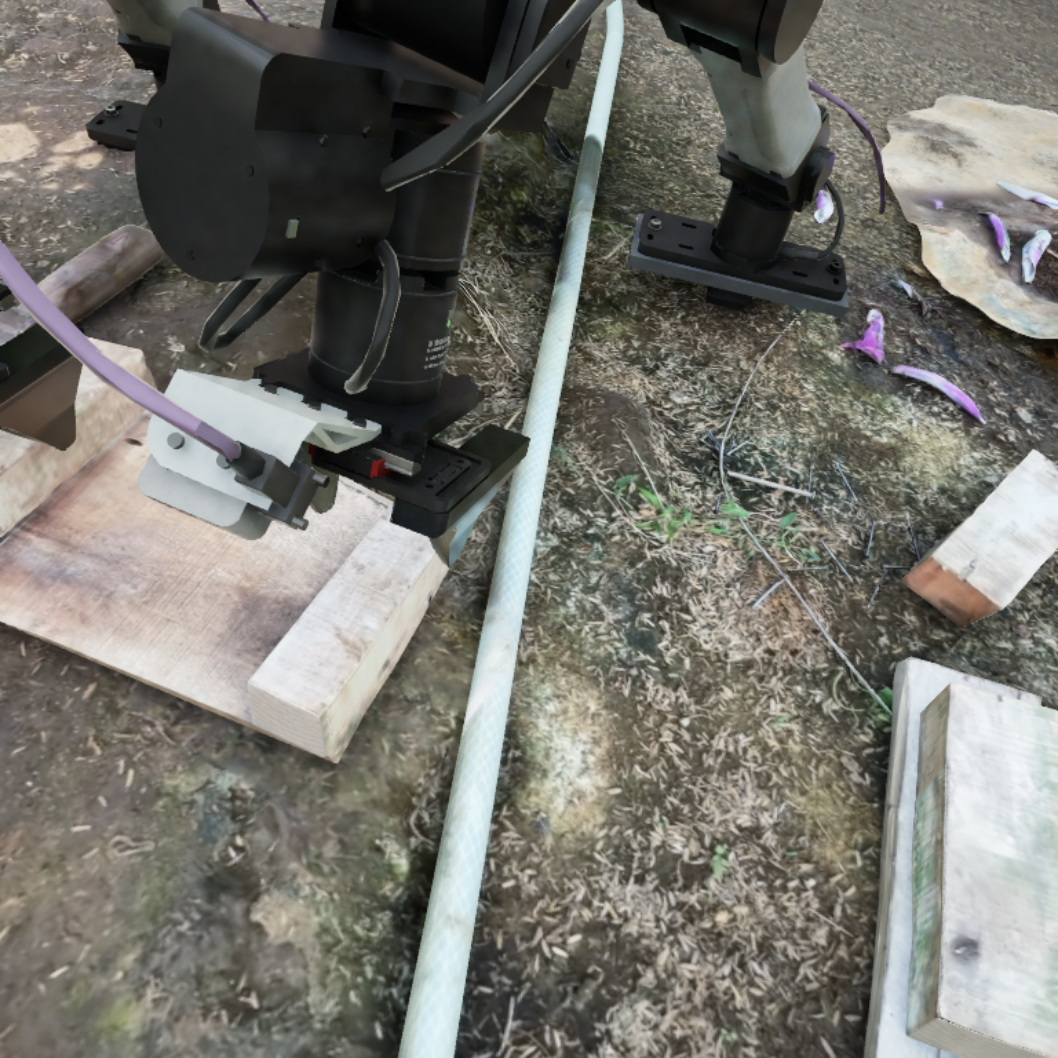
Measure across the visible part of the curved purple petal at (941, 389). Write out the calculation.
True size: about 8.3 cm
Endpoints: (899, 366), (979, 410)
Size in the image = sqrt((979 - 899)^2 + (410 - 366)^2) = 91 px
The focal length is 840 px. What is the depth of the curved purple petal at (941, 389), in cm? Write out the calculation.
Depth = focal length * true size / size in the image = 840 * 8.3 / 91 = 76.6 cm
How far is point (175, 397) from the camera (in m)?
0.294
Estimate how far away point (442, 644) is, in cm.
52.7
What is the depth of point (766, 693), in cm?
55.3
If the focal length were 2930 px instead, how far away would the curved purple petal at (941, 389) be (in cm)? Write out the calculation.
Depth = focal length * true size / size in the image = 2930 * 8.3 / 91 = 267.2 cm
